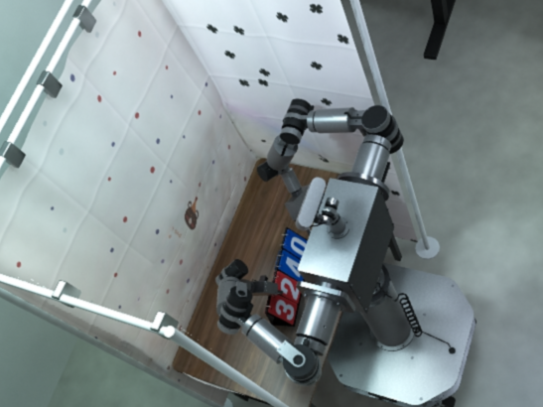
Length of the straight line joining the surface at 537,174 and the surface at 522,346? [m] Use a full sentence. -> distance from the surface at 537,174 to the surface at 522,346 is roughly 0.89 m
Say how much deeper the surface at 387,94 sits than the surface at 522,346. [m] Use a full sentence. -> The extra depth of the surface at 387,94 over the surface at 522,346 is 0.82 m.
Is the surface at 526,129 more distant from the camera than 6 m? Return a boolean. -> False
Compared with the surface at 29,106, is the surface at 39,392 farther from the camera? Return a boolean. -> True
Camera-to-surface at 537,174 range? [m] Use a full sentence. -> Along the camera's viewing axis, the surface at 537,174 is 3.61 m out.
